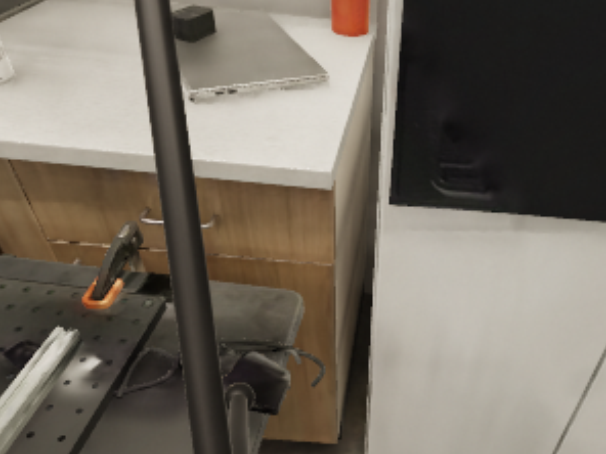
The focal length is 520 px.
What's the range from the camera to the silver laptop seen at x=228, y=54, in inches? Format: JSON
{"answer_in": 38.5}
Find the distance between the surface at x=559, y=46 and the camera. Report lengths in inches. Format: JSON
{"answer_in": 15.6}
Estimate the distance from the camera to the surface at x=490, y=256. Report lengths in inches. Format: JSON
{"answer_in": 21.5}
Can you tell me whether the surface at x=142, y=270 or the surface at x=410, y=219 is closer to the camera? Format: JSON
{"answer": "surface at x=410, y=219"}
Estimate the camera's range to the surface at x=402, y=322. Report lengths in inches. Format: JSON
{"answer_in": 25.0}
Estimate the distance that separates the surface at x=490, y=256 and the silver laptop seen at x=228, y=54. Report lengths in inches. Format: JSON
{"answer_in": 25.0}
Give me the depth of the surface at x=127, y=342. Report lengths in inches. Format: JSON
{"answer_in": 21.4}
